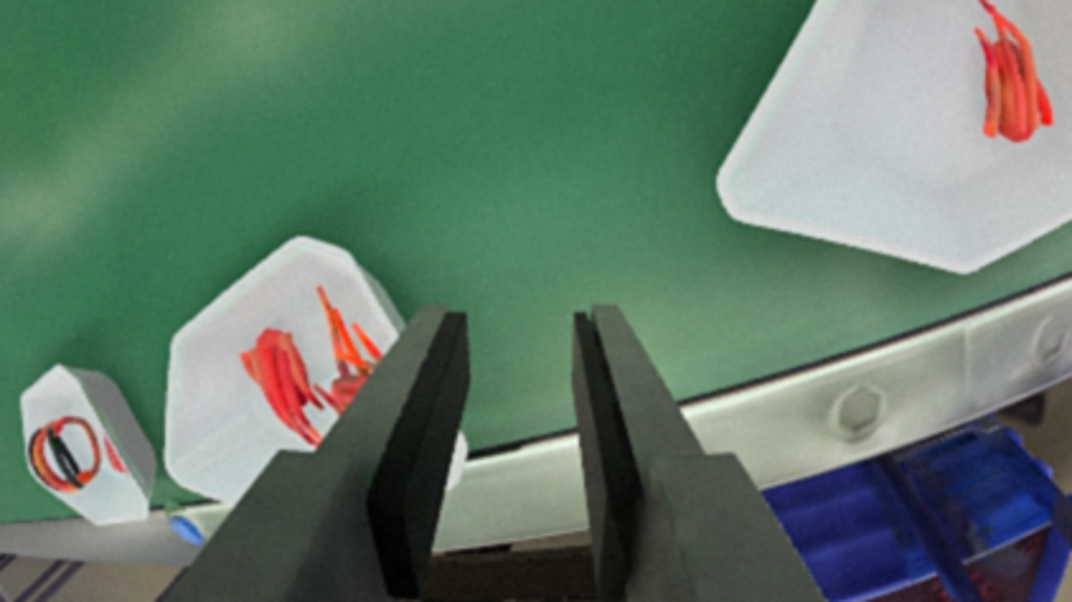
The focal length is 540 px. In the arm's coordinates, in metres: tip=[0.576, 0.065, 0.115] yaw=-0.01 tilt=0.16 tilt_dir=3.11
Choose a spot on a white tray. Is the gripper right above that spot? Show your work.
White tray: pixel (862, 113)
Spot straight below the gripper: (567, 250)
Offset right in the image ≈ 0.080 m
Offset up in the image ≈ 0.044 m
Image right, in the arm's axes = (cos(yaw), sin(yaw)) = (cos(-0.01), sin(-0.01)) = (1.000, -0.010)
Image up, in the arm's axes = (-sin(yaw), cos(yaw)) = (0.010, 1.000)
Move = offset right · image right + offset up · image up = 0.080 · (1.000, -0.010) + 0.044 · (0.010, 1.000) = (0.080, 0.043) m
Target = tip + move = (0.576, 0.065) + (0.080, 0.043) = (0.656, 0.108) m
Length of the move = √(0.080² + 0.043²) = 0.091 m
Lined up (within 0.02 m)? 0.091 ≥ 0.02, so no
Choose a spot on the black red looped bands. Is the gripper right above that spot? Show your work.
Black red looped bands: pixel (74, 486)
Spot straight below the gripper: (567, 250)
Offset right in the image ≈ -0.246 m
Offset up in the image ≈ -0.113 m
Image right, in the arm's axes = (cos(yaw), sin(yaw)) = (cos(-0.01), sin(-0.01)) = (1.000, -0.010)
Image up, in the arm's axes = (-sin(yaw), cos(yaw)) = (0.010, 1.000)
Move = offset right · image right + offset up · image up = -0.246 · (1.000, -0.010) + (-0.113) · (0.010, 1.000) = (-0.247, -0.111) m
Target = tip + move = (0.576, 0.065) + (-0.247, -0.111) = (0.329, -0.046) m
Length of the move = √((-0.247)² + (-0.111)²) = 0.271 m
Lined up (within 0.02 m)? 0.271 ≥ 0.02, so no
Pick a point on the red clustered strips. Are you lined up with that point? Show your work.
Red clustered strips: pixel (288, 387)
Spot straight below the gripper: (567, 250)
Offset right in the image ≈ -0.090 m
Offset up in the image ≈ -0.044 m
Image right, in the arm's axes = (cos(yaw), sin(yaw)) = (cos(-0.01), sin(-0.01)) = (1.000, -0.010)
Image up, in the arm's axes = (-sin(yaw), cos(yaw)) = (0.010, 1.000)
Move = offset right · image right + offset up · image up = -0.090 · (1.000, -0.010) + (-0.044) · (0.010, 1.000) = (-0.090, -0.043) m
Target = tip + move = (0.576, 0.065) + (-0.090, -0.043) = (0.486, 0.022) m
Length of the move = √((-0.090)² + (-0.043)²) = 0.100 m
Lined up (within 0.02 m)? 0.100 ≥ 0.02, so no
